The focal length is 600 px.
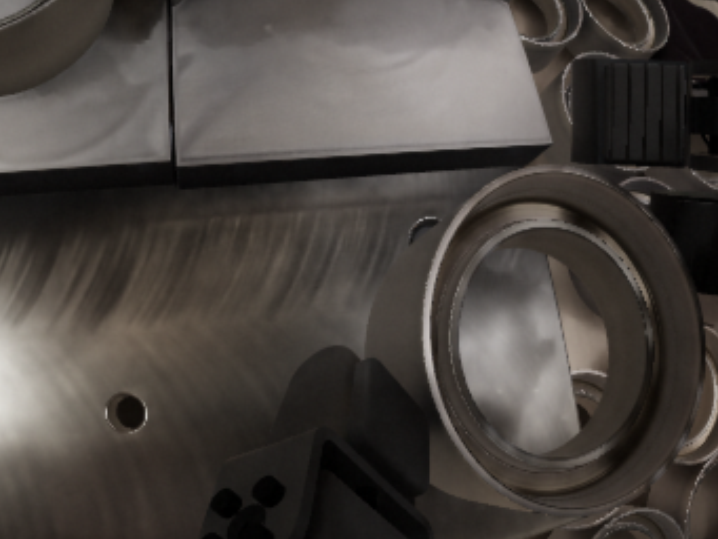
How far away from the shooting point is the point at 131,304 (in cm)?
16.0

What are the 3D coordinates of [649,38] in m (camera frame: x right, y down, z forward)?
(0.184, -0.137, 0.323)

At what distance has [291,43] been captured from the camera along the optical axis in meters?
0.170

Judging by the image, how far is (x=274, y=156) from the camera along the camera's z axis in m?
0.160

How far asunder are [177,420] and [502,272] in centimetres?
10.8

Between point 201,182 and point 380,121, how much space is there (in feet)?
0.181

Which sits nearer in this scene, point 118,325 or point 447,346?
point 447,346

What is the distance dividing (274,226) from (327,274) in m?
0.021

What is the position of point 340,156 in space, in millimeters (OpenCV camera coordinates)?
(-5, -31, 165)

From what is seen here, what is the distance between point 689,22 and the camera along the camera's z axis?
13.48 inches

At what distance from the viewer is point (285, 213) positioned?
17.7cm

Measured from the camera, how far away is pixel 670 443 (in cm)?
11.2

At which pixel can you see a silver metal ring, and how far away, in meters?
(668, 310), 0.127 meters

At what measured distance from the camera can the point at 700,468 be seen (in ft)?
0.830

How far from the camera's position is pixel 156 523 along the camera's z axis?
0.148 metres

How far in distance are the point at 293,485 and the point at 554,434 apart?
0.133 meters

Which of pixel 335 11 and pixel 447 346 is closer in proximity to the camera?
pixel 447 346

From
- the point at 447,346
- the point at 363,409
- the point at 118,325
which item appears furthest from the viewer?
the point at 118,325
